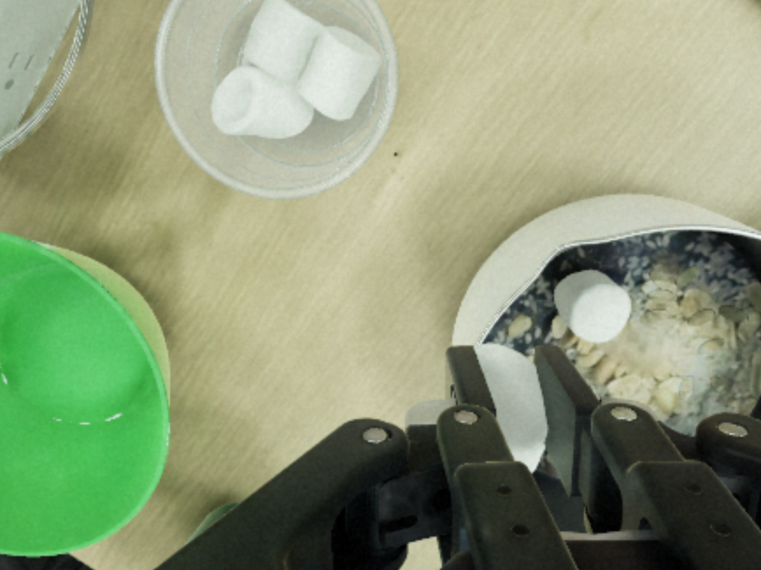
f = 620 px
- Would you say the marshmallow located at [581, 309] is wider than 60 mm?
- no
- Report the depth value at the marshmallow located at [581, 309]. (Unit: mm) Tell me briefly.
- 271 mm.
